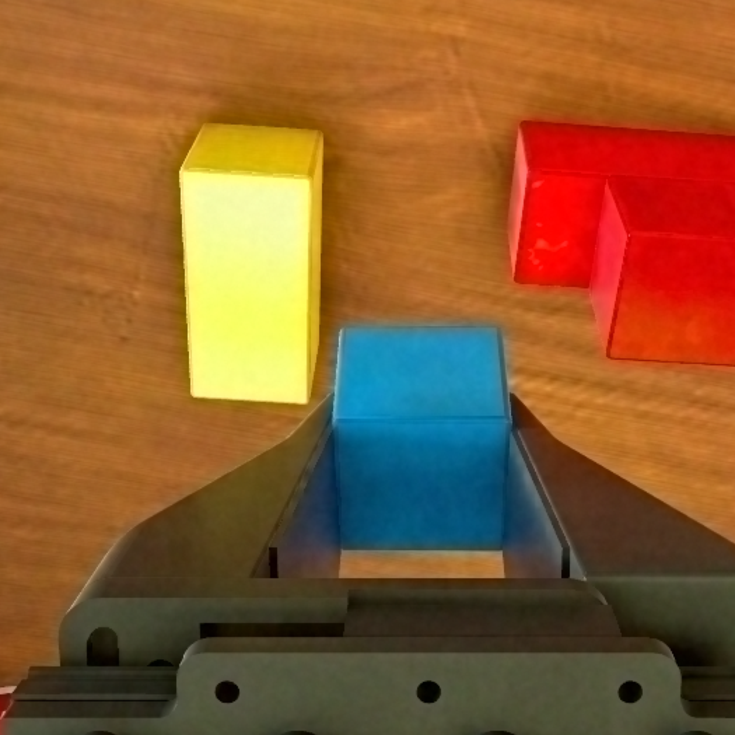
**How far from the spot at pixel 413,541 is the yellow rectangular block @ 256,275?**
About 9.1cm

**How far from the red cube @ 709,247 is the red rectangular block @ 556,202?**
About 4.0cm

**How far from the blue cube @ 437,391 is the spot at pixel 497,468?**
About 1.6cm

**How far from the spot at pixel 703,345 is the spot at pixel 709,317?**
About 0.7cm

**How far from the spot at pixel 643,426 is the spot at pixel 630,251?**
About 10.6cm

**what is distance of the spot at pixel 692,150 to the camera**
About 25.9cm

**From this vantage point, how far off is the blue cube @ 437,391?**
About 18.9cm

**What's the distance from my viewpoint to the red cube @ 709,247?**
About 22.1cm

